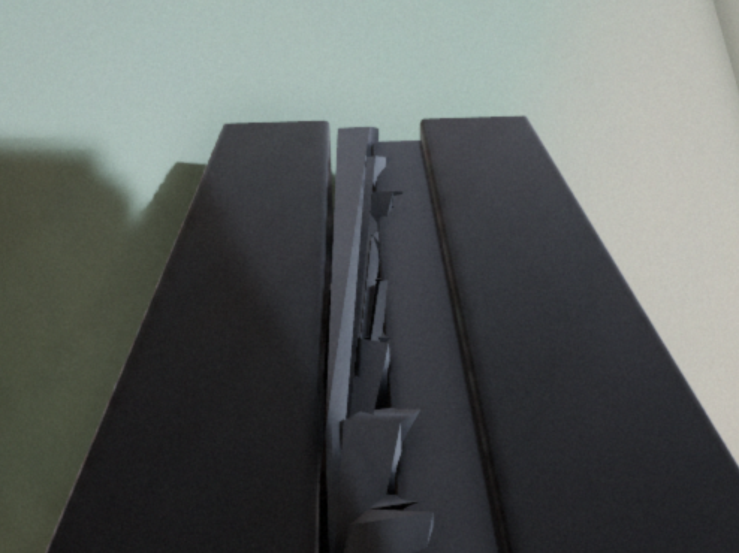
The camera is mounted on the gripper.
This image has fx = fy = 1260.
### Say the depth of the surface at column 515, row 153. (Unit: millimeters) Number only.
70

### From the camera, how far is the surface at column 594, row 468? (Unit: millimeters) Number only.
39

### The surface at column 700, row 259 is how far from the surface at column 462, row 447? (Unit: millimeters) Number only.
124

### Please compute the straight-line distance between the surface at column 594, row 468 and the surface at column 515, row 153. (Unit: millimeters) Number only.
33

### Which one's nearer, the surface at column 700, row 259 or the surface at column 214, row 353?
surface at column 214, row 353

